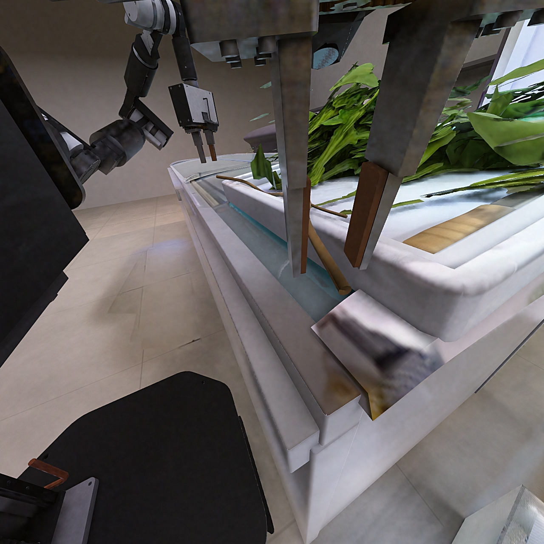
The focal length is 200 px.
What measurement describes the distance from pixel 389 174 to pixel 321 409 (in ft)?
0.359

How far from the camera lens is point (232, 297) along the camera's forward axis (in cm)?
21.7

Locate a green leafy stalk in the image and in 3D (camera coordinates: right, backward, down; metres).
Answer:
[531,104], at (0.471, -0.358, -0.304)

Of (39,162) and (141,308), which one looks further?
(141,308)

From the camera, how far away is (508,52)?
3.137 ft

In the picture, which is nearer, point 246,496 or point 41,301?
point 41,301

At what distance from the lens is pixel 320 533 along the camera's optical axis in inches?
21.24

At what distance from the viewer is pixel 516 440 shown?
2.169 feet

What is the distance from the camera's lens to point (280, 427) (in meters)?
0.114

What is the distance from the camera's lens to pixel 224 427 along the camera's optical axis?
1.643 ft

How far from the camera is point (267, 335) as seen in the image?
16.3 centimetres

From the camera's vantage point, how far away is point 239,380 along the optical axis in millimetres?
912

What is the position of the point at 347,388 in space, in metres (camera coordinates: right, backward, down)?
(0.040, -0.106, 0.062)

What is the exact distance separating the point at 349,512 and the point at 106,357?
1.268 m

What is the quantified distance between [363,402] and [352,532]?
2.599ft

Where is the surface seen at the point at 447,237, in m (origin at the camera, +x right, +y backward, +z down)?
(0.110, -0.124, -0.022)

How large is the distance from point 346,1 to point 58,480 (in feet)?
2.515

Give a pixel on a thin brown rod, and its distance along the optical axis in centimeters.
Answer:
(343, 289), 8.6 centimeters
